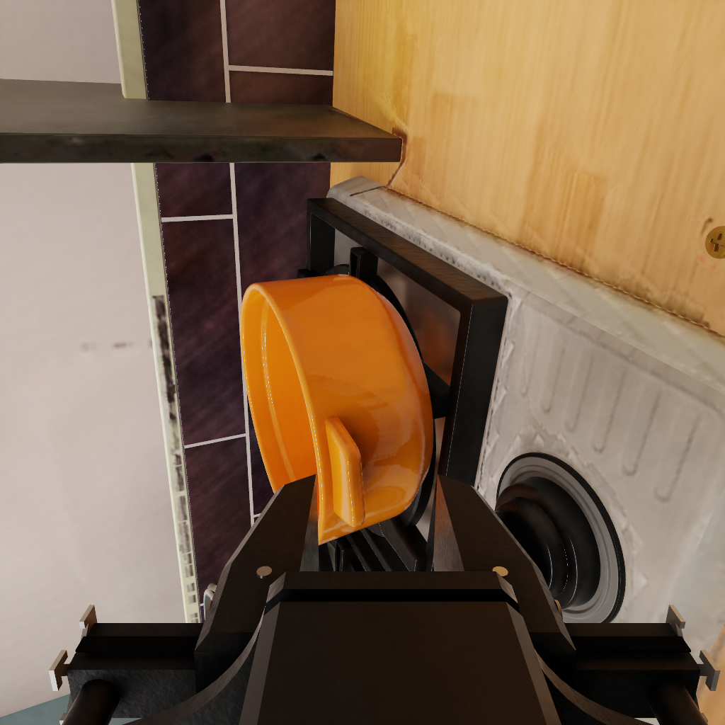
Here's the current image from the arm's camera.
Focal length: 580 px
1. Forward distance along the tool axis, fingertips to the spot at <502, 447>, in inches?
1.9
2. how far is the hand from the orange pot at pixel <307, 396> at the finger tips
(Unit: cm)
3.9
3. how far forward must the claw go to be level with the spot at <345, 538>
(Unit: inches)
5.1
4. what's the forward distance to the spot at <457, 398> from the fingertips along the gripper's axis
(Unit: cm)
4.8
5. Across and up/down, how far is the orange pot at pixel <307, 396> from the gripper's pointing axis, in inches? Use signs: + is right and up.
-0.7, 0.8
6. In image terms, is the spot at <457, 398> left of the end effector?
No
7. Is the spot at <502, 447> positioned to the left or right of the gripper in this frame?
right
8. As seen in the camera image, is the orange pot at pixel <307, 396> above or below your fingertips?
Above
